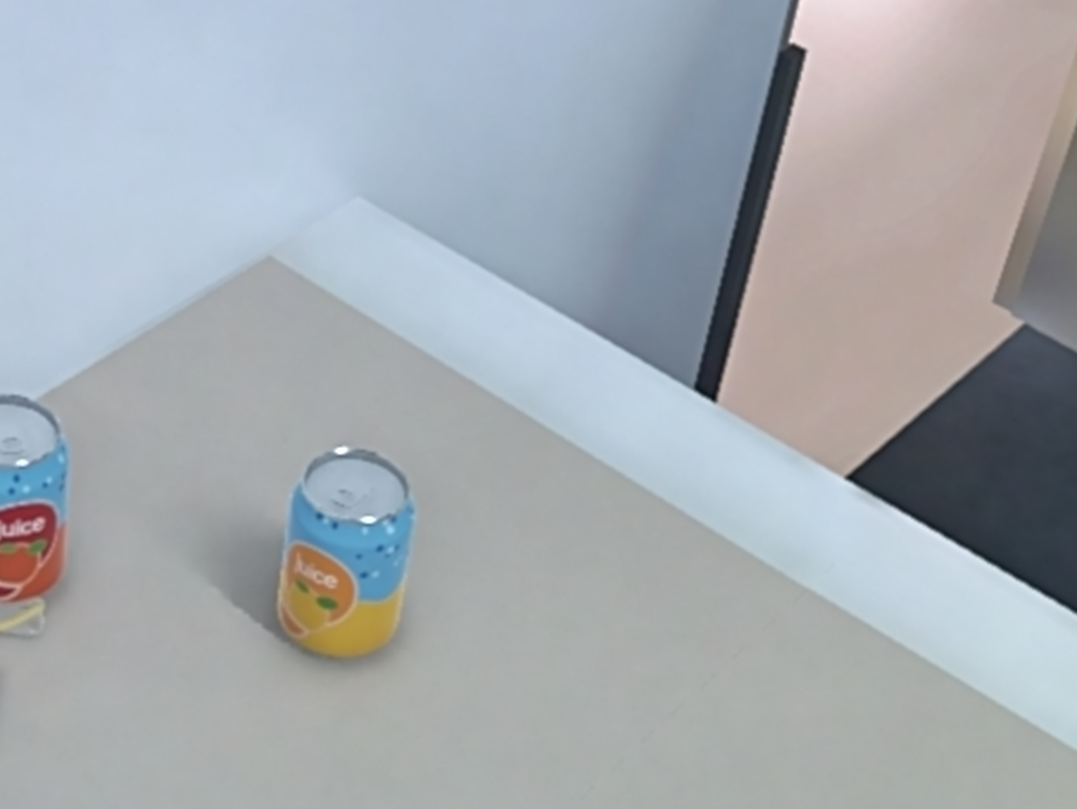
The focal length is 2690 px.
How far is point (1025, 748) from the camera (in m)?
1.384
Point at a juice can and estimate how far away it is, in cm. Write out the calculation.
Position in the image: (22, 448)
Endpoints: (4, 394), (4, 601)
Apparent size = 601 - 394 = 207 px
Physical size ≈ 10.2 cm
Depth = focal length × physical size / apparent size = 2690 × 10.2 / 207 = 132.6 cm
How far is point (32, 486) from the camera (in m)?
1.282
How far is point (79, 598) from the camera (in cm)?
134.6
